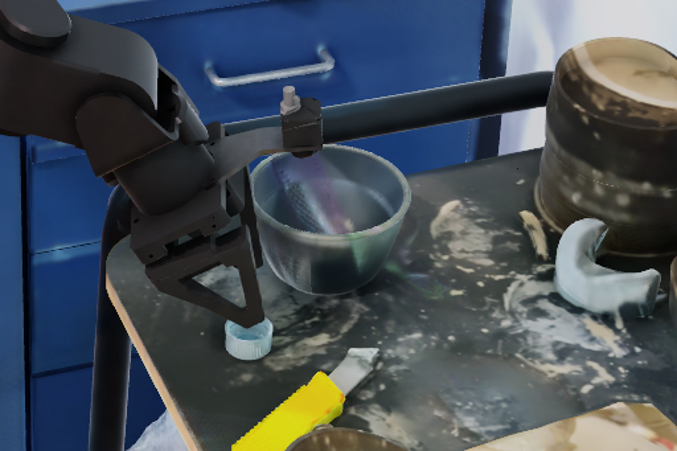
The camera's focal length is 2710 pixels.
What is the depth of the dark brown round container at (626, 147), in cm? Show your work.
Physical size ~ 15.5 cm
Opposite edges: (615, 247), (638, 39)
Size in the image = sqrt((638 - 615)**2 + (247 - 39)**2) = 209 px
Distance from the camera = focal length * physical size / size in the image = 2710 * 15.5 / 209 = 201.0 cm
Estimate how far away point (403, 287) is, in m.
1.84
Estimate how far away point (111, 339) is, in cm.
196.7
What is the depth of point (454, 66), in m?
2.33
